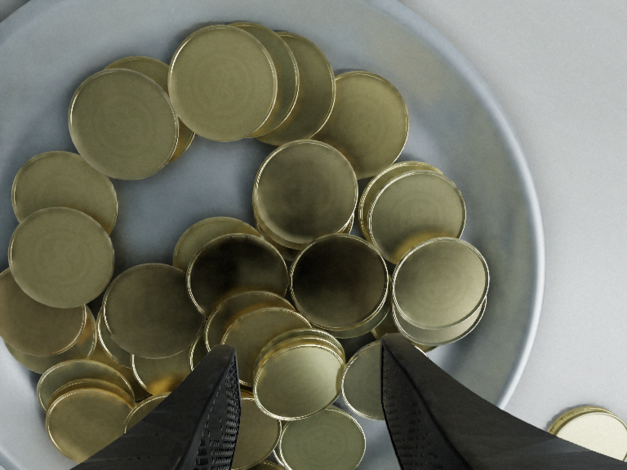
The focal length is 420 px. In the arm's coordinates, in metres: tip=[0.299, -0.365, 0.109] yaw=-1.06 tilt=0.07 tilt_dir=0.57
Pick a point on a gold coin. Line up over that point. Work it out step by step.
Gold coin: pixel (41, 250)
Where the gripper would land: (307, 329)
Offset right in the picture ≈ -0.085 m
Offset up in the picture ≈ 0.032 m
Picture right, in the arm's axes = (cos(yaw), sin(yaw)) = (cos(-1.06), sin(-1.06)) = (0.489, -0.872)
Picture up, in the arm's axes = (-sin(yaw), cos(yaw)) = (0.872, 0.489)
Move = offset right · picture right + offset up · picture up = -0.085 · (0.489, -0.872) + 0.032 · (0.872, 0.489) = (-0.014, 0.090) m
Goal = tip + move = (0.299, -0.365) + (-0.014, 0.090) = (0.285, -0.275) m
Length of the move = √((-0.014)² + 0.090²) = 0.091 m
Lined up already (within 0.02 m)? 0.091 ≥ 0.02, so no
